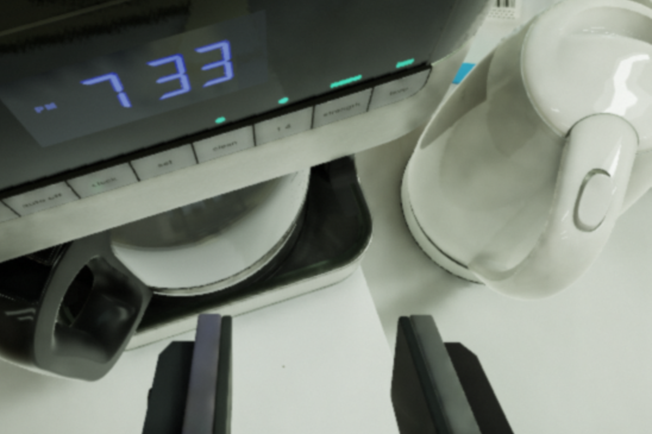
Q: lateral offset of the spot at pixel (x=180, y=313) from the end effector's fingertips. I need it in cm.
6.2 cm to the left
remaining gripper advance to the white electric kettle seen at (x=531, y=145)? I need it in cm.
24.7 cm
How far should I advance the hand so its fingertips are level with the spot at pixel (x=180, y=313)? I need it in cm.
20.8 cm
